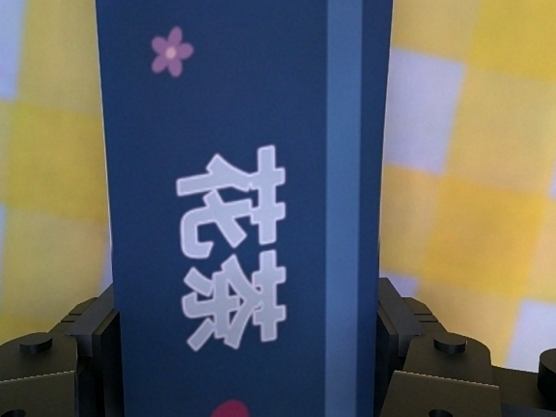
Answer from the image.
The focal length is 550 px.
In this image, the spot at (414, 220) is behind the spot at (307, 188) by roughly 40 millimeters.
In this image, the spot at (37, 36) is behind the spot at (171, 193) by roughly 32 millimeters.
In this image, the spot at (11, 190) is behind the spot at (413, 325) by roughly 41 millimeters.
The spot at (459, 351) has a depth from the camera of 84 millimeters.
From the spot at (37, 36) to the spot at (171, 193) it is 64 millimeters.
